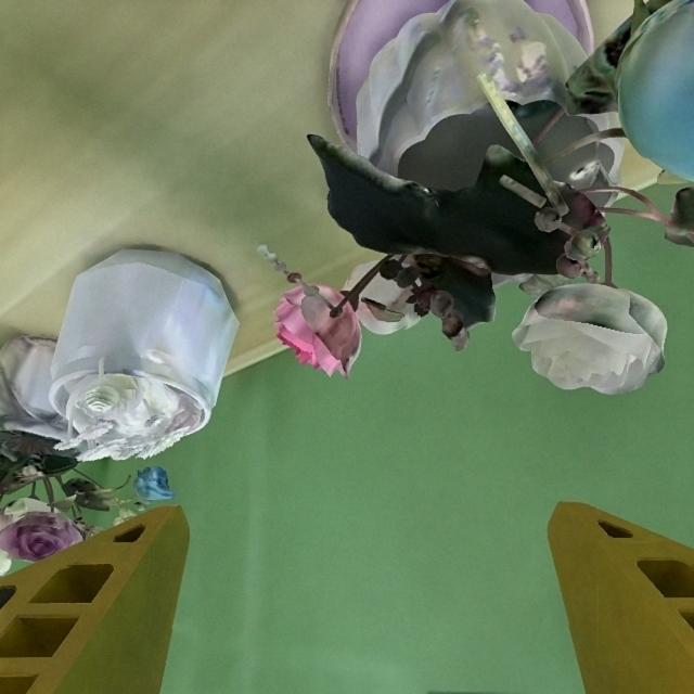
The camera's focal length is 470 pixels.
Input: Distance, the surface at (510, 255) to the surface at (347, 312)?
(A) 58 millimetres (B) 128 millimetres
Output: (A) 58 millimetres
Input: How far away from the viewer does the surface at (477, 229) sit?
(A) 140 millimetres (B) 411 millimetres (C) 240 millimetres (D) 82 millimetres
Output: (A) 140 millimetres
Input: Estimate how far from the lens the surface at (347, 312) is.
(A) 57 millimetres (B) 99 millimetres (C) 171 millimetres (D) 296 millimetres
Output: (C) 171 millimetres
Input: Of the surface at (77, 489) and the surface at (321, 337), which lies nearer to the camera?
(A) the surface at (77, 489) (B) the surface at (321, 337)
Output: (B) the surface at (321, 337)
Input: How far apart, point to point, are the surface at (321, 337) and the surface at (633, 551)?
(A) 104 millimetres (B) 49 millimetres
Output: (A) 104 millimetres
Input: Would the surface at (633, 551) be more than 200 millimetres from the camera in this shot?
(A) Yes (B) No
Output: (B) No
